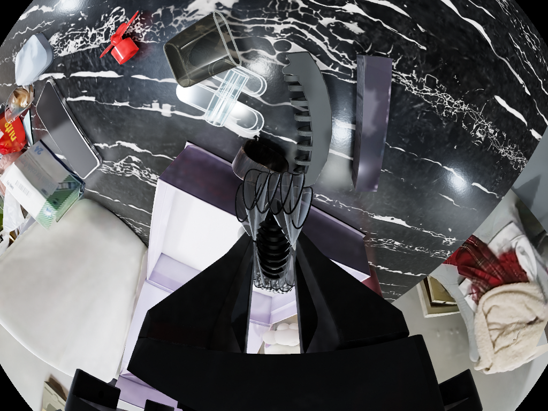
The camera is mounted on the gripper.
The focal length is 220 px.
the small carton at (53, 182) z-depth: 7.9 in
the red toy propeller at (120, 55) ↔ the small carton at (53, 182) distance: 9.2 in
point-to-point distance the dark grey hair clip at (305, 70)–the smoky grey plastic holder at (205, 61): 2.7 in
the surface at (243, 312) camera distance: 3.6 in
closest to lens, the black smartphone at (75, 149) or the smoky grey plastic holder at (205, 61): the smoky grey plastic holder
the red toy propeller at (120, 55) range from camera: 4.5 in
